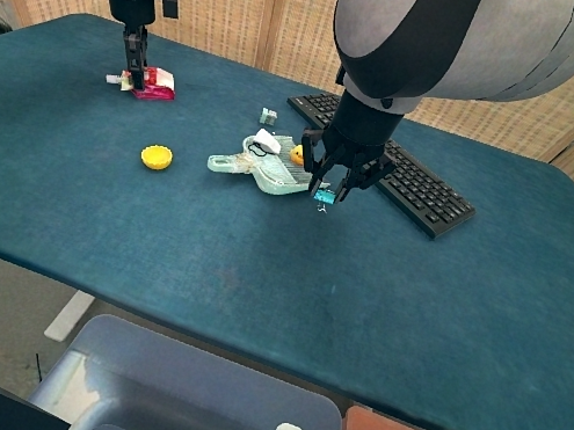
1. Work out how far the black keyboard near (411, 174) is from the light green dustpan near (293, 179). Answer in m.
0.259 m
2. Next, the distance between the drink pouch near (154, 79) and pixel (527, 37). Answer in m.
0.611 m
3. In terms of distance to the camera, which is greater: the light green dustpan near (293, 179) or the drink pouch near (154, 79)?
the drink pouch
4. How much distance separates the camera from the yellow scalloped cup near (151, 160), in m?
0.477 m
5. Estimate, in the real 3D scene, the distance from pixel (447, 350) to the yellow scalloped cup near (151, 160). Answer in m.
0.511 m
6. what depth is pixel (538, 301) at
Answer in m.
0.495 m
